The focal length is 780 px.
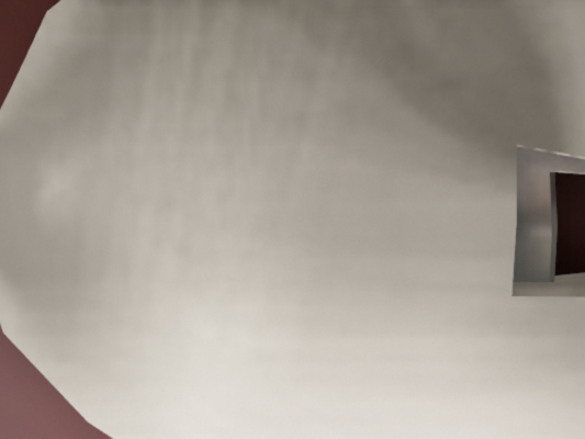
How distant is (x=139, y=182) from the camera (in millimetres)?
114

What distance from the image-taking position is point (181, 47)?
11.3 cm

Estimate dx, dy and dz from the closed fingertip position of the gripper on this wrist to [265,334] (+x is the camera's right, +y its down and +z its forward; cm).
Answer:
(0.0, 1.3, 1.7)

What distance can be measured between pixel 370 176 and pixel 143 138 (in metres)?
0.03

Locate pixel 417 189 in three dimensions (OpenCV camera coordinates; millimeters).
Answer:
(18, -4, 114)

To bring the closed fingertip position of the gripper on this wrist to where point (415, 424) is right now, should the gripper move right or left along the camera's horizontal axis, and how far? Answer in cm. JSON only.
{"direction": "right", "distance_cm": 2.3}

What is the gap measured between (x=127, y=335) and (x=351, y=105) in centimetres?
4.8

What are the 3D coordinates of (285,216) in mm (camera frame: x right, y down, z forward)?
(-1, 0, 114)

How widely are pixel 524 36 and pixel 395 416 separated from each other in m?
0.06

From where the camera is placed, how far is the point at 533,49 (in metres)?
0.11

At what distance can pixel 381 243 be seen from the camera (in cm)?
11.4

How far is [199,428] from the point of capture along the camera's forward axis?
117 mm

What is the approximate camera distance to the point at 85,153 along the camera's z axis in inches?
4.50

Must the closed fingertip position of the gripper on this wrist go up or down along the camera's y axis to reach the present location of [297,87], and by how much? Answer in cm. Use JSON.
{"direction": "up", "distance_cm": 2.4}

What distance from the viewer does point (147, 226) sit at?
0.12m

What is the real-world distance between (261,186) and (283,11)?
1.00 inches

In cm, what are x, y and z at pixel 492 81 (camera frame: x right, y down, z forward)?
(2.9, -2.0, 11.3)

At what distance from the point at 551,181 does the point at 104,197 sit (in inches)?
2.97

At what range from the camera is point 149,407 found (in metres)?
0.12

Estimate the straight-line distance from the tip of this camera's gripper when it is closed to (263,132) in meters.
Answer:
0.02

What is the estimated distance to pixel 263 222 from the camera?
0.12 m

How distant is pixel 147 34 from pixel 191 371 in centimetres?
5.0
